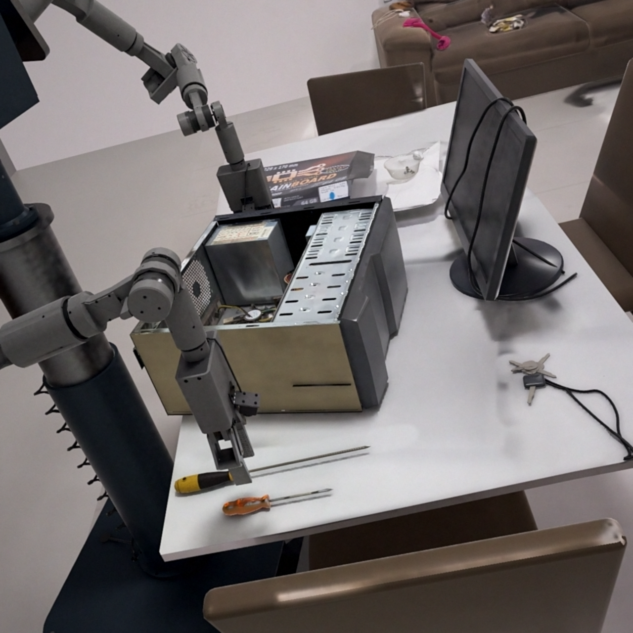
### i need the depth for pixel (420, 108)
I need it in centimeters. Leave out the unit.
230

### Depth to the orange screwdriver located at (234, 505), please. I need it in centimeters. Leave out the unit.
104

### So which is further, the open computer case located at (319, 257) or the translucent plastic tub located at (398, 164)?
translucent plastic tub

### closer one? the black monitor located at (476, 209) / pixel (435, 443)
pixel (435, 443)

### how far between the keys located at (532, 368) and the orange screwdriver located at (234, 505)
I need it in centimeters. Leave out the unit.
52

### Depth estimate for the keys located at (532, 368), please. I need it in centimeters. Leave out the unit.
114

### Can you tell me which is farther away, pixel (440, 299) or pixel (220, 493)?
pixel (440, 299)

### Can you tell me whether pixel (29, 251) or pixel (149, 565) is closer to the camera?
pixel (29, 251)

